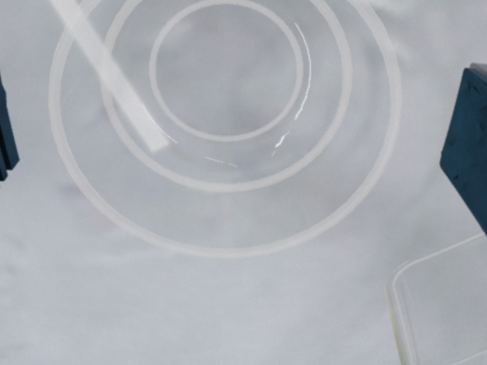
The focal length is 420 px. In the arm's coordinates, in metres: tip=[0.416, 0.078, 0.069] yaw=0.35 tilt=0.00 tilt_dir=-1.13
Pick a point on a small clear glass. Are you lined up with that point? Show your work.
Small clear glass: at (180, 51)
Where the gripper would land: (228, 37)
Error right in the image ≈ -0.014 m
Error up in the image ≈ -0.004 m
Image right, in the arm's axes = (cos(yaw), sin(yaw)) = (cos(0.35), sin(0.35)) = (0.939, 0.343)
Image up, in the arm's axes = (-sin(yaw), cos(yaw)) = (-0.343, 0.939)
Move = error right × image right + error up × image up = -0.014 × (0.939, 0.343) + (-0.004) × (-0.343, 0.939) = (-0.012, -0.009) m
Target = tip + move = (0.416, 0.078) + (-0.012, -0.009) = (0.404, 0.069) m
Length of the move = √((-0.012)² + (-0.009)²) = 0.015 m
Lined up (within 0.02 m)? 0.015 < 0.02, so yes
